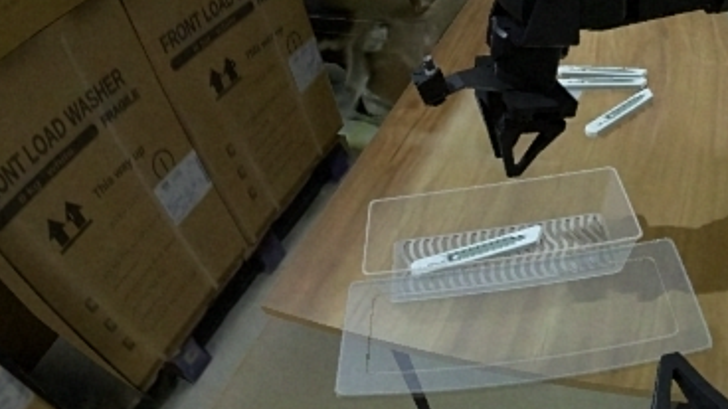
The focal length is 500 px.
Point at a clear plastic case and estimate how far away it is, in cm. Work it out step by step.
Pixel: (604, 192)
Endpoints: (366, 242), (630, 204)
Span in pixels = √((630 − 366)² + (242 − 204)²) = 267 px
Real span ≈ 29.3 cm
Depth = focal length × real span ÷ span in pixels = 500 × 29.3 ÷ 267 = 54.9 cm
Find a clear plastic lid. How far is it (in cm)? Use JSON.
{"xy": [566, 305], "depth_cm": 36.6}
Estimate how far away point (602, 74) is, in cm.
77.8
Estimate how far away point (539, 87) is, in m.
0.422
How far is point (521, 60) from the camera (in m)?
0.410
